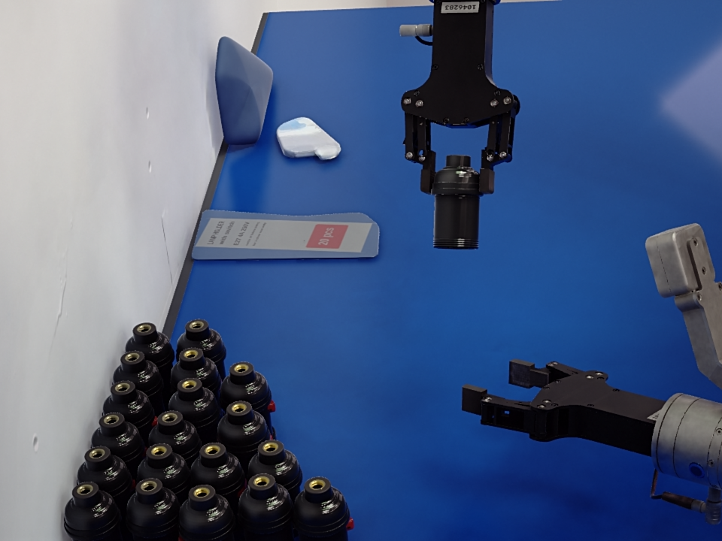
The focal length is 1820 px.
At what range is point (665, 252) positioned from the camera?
1.211 m

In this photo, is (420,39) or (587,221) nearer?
(420,39)

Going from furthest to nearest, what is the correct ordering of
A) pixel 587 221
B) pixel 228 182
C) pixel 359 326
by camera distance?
pixel 228 182
pixel 587 221
pixel 359 326

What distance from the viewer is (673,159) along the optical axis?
71.18 inches

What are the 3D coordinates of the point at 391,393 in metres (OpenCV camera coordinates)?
(0.025, 0.101, 1.505)

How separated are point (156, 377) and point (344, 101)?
2.006 feet

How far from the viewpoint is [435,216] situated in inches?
55.97

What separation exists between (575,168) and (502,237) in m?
0.149

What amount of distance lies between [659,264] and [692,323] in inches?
1.77

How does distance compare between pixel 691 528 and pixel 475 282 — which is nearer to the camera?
pixel 691 528

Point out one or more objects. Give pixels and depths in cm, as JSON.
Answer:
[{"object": "blue-grey angular block", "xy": [242, 87], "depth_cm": 187.7}, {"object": "black lamp holder", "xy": [89, 505], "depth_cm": 130.4}]

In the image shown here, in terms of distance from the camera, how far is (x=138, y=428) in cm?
141.3

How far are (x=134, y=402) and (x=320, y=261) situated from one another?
33.3cm

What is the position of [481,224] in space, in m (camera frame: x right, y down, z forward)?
(0.115, -0.044, 1.730)

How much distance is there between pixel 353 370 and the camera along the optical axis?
5.048 feet

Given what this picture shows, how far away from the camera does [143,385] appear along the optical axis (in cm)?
144.4

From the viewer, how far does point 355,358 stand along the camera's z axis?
155.4 centimetres

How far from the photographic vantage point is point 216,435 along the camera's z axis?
1388 millimetres
